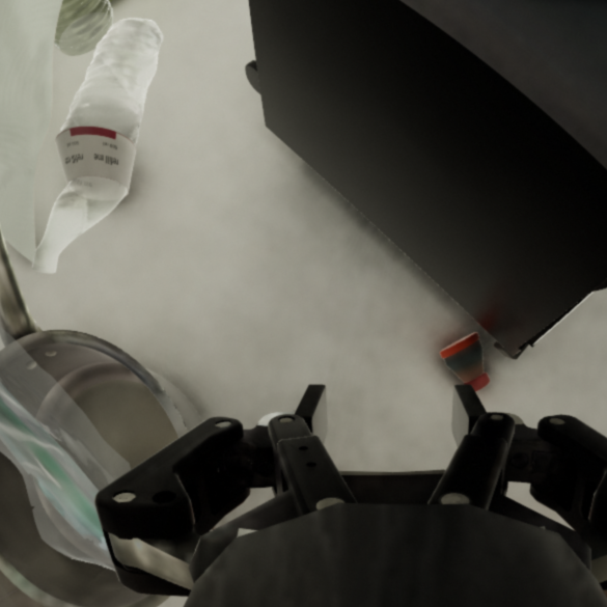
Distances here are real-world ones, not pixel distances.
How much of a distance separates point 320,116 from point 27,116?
0.627 feet

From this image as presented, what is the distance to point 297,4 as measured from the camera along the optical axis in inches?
6.68

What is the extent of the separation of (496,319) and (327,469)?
17.8 centimetres

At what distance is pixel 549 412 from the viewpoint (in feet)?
0.933

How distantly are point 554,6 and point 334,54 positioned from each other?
93 mm

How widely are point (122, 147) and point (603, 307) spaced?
360 millimetres

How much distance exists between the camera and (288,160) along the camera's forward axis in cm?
33.0

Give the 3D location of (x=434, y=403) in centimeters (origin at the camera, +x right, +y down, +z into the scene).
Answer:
(8.2, 6.4, 29.0)

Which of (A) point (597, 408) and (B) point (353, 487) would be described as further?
(A) point (597, 408)

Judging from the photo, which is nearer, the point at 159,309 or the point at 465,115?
the point at 465,115

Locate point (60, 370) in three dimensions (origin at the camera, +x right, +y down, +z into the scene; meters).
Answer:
(-0.156, 0.043, 0.274)

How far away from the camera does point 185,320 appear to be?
30.8 cm

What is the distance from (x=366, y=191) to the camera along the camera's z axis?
0.852 feet

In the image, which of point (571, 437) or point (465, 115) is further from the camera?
point (465, 115)

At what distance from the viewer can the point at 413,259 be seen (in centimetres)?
28.1

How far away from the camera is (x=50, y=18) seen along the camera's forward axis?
224mm

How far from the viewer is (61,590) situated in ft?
0.685

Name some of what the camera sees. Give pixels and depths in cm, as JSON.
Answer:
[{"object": "clear crushed bottle", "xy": [107, 111], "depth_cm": 29.2}, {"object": "black box-shaped appliance", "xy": [457, 162], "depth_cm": 17.1}, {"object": "large pale sheet", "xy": [5, 71], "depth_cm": 25.2}]
